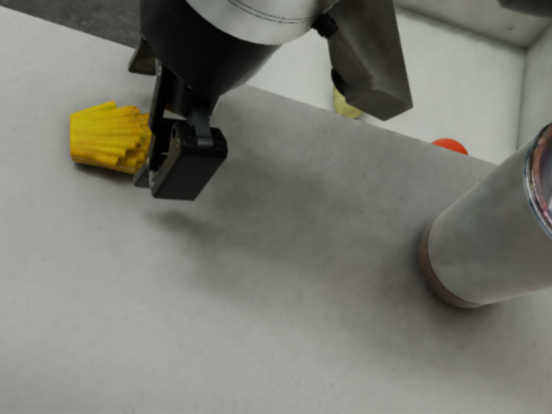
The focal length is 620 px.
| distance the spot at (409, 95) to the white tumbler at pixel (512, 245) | 10.6 centimetres |
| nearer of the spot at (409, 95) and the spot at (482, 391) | the spot at (409, 95) |
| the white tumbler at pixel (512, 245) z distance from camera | 35.5 centimetres |
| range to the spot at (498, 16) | 73.7 centimetres |
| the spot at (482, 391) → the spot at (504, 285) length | 10.5 centimetres |
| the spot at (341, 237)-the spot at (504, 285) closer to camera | the spot at (504, 285) |
